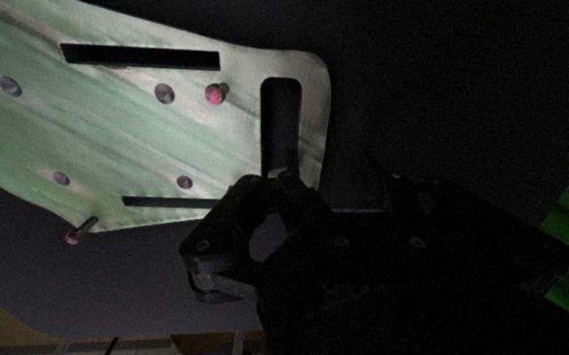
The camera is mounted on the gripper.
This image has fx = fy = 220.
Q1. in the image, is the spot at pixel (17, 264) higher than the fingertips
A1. no

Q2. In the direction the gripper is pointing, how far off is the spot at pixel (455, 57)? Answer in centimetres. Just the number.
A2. 2.3

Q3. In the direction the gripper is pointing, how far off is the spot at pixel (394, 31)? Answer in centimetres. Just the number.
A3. 2.2

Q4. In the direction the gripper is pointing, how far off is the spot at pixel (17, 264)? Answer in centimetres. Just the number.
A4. 2.1

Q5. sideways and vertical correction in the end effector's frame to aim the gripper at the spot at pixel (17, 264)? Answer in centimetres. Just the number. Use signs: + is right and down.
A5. [-35.2, 14.8]

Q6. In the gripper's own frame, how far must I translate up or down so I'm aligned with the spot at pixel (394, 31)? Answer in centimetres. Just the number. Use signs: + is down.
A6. -8.4

